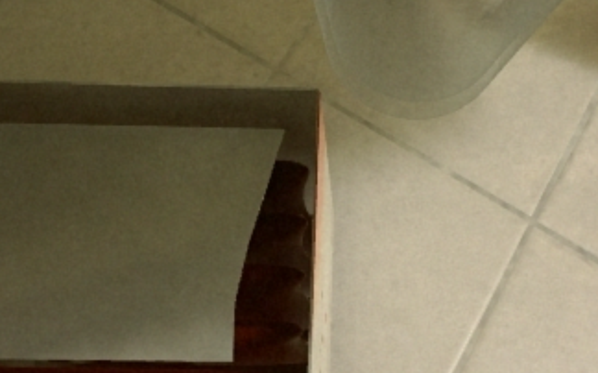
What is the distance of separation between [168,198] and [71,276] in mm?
21

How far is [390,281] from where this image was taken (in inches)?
8.91

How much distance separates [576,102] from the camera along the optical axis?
234 millimetres

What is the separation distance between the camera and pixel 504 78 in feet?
0.781

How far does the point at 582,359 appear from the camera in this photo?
0.710ft

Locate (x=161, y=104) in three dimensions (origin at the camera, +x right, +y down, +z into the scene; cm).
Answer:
(-2.4, -1.5, 11.9)

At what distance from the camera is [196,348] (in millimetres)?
114

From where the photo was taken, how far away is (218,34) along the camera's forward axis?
0.250 meters

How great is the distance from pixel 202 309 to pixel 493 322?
138mm

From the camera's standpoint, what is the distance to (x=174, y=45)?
0.250 m

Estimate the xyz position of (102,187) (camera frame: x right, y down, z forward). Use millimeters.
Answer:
(-33, 0, 114)

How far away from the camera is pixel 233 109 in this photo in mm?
120

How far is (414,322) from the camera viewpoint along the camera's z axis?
22.3 centimetres

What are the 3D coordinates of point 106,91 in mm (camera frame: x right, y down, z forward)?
(-33, -17, 114)

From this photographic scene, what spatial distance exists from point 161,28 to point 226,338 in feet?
0.552
